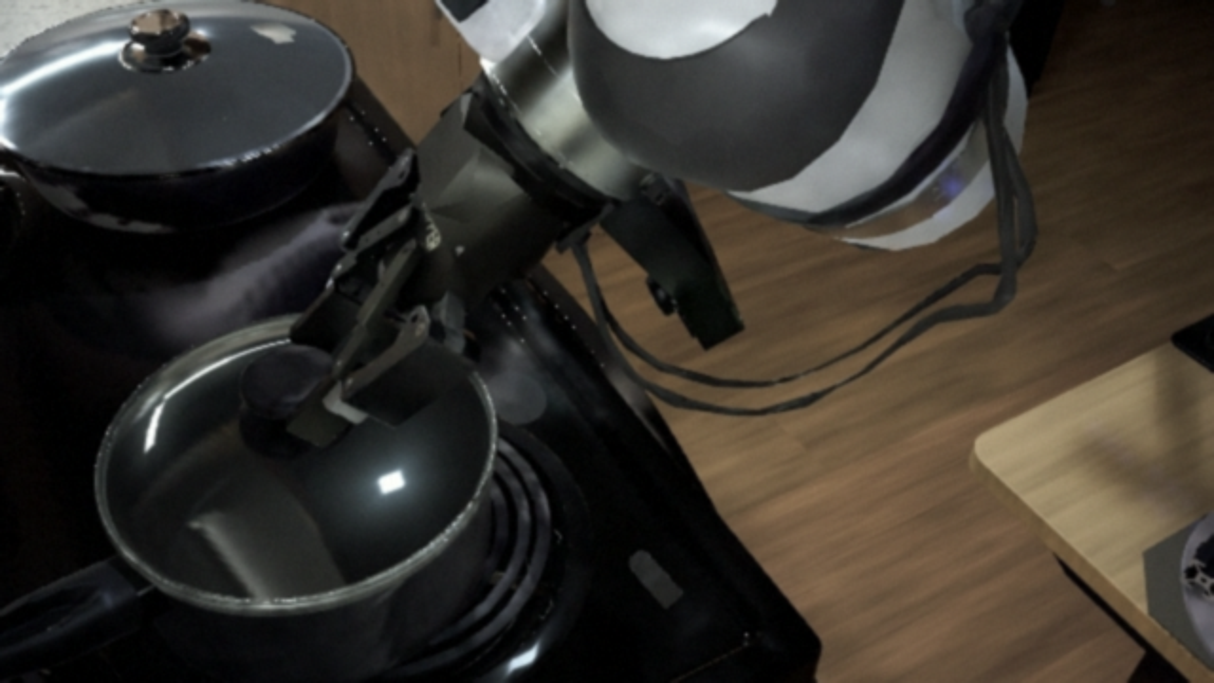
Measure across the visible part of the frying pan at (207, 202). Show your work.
Physical size ≈ 19.3 cm
Edges: (49, 202), (327, 160)
Size in pixels = sqrt((327 - 49)^2 + (202 - 160)^2) = 281 px
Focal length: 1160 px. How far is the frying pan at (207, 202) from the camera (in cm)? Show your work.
Distance = focal length * physical size / size in pixels = 1160 * 19.3 / 281 = 79.7 cm
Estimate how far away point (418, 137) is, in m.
2.20
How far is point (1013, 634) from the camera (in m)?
1.72
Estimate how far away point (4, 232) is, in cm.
87.5
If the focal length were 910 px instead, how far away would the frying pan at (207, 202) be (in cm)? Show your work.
Distance = focal length * physical size / size in pixels = 910 * 19.3 / 281 = 62.5 cm
